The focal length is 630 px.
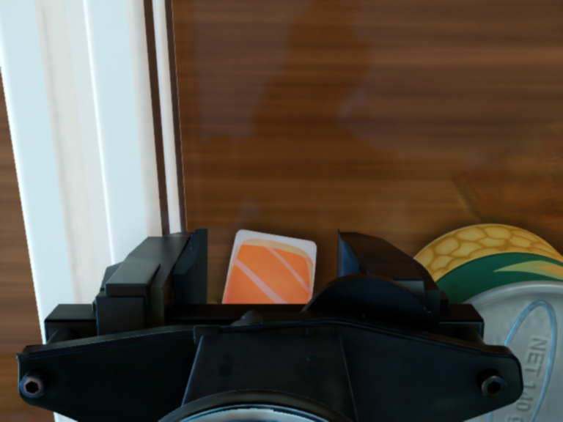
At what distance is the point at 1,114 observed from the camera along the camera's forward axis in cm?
20.6

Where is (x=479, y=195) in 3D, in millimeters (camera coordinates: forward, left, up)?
(209, -66, 5)

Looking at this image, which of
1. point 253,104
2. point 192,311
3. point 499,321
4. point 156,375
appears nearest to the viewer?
point 156,375

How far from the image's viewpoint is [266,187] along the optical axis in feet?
0.690

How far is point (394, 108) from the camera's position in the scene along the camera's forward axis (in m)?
0.200

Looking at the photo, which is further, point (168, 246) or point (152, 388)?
point (168, 246)

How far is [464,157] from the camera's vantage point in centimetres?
20.5

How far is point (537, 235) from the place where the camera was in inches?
8.36

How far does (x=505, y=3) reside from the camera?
0.621 ft

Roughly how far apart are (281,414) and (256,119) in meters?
0.137

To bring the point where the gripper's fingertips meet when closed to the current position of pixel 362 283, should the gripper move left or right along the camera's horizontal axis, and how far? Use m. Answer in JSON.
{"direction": "right", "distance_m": 0.019}

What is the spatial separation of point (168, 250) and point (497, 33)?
119 millimetres

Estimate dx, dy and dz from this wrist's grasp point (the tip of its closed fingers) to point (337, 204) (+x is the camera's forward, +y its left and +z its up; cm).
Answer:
(2.3, -2.1, 1.9)

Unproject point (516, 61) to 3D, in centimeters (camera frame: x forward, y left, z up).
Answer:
(19.4, -7.3, 4.7)

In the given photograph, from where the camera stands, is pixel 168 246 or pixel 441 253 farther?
pixel 441 253

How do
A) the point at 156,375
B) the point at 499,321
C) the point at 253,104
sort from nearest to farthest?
the point at 156,375, the point at 499,321, the point at 253,104

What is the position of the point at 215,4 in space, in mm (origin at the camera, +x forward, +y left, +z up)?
(192, 20, 64)

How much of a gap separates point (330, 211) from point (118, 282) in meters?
0.094

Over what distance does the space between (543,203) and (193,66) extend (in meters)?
0.123

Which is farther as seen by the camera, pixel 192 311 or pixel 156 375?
pixel 192 311

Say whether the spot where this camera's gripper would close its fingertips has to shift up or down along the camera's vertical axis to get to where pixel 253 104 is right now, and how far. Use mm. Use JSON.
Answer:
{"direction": "up", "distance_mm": 51}

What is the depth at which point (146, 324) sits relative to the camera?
0.137 m

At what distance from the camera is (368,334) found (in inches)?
4.85

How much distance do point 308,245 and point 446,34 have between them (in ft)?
0.262

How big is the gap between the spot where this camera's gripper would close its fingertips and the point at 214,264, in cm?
3.8

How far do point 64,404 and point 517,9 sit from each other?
6.51 inches

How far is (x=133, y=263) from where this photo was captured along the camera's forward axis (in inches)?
5.87
